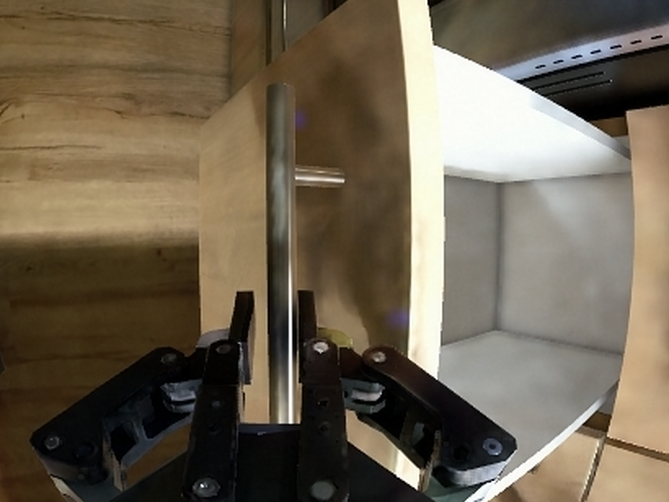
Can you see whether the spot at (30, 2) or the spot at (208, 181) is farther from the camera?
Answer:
Probably the spot at (30, 2).
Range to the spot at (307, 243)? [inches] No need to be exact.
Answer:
About 8 in from the camera.
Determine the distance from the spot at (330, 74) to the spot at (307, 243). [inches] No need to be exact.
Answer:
About 3 in, straight-line.
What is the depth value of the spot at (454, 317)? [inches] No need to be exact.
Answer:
Depth: 22 in.
